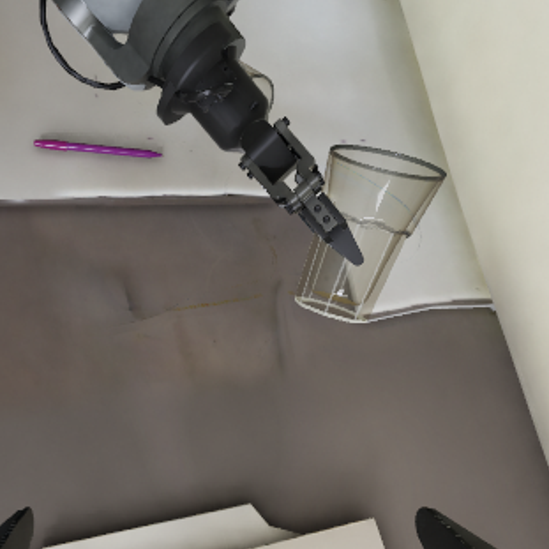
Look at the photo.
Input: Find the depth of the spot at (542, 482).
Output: Approximately 20.9 in
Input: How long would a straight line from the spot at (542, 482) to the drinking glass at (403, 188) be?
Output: Approximately 15.2 in
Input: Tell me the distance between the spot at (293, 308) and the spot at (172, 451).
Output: Approximately 8.7 in
